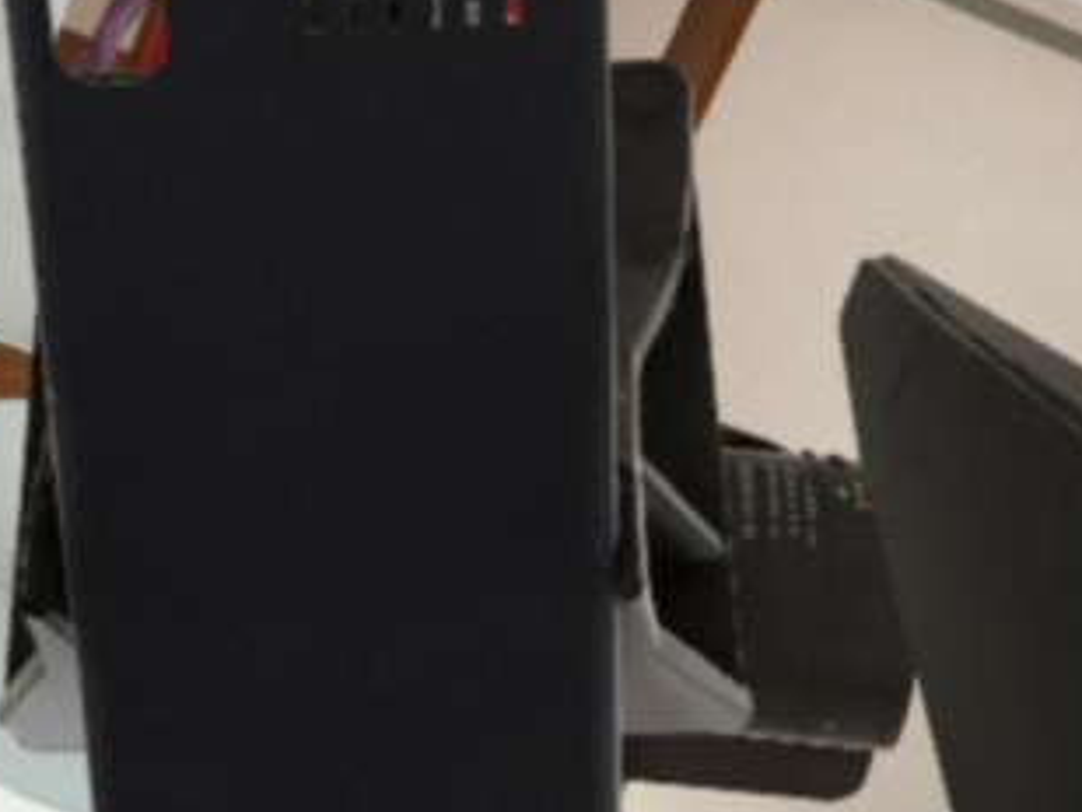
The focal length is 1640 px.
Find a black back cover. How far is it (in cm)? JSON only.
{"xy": [351, 481], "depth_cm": 15.0}
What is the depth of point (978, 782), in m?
0.124
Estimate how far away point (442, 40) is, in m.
0.140
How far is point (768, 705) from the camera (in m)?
0.310
